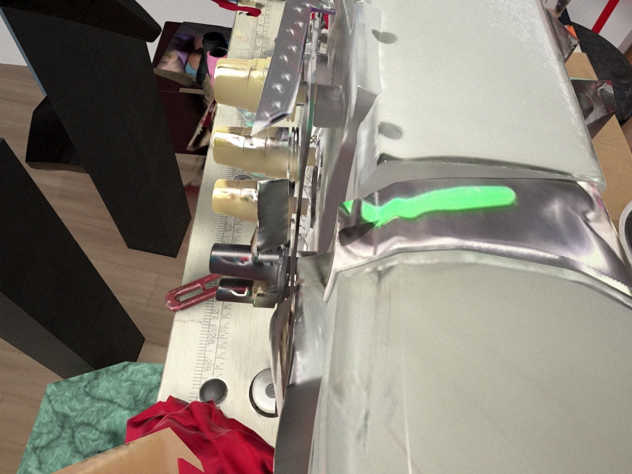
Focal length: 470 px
Question: I'd like the distance from the camera to the sewing machine tension knob near column 250, row 155. I need it in cm. Digits only.
Answer: 23.0

Question: I'd like the distance from the camera to the spot at column 332, row 402. I need it in cm. Digits only.
Answer: 14.7

Question: I'd like the distance from the camera to the spot at column 607, row 69. I need it in cm. Digits only.
Answer: 99.5

Question: I'd like the distance from the camera to the spot at column 355, row 378. I need it in cm. Digits only.
Answer: 14.7

Question: I'd like the distance from the camera to the spot at column 519, row 336. I need it in cm. Digits only.
Answer: 14.8

Question: I'd like the distance from the camera to the spot at column 506, row 343. I need it in cm. Digits only.
Answer: 14.6

Question: distance camera the spot at column 471, row 48
I need it in cm. Digits only.
Answer: 21.6

Question: From where this photo was taken, how far away is the spot at column 96, row 439 in cm? Digits only.
Answer: 84.4

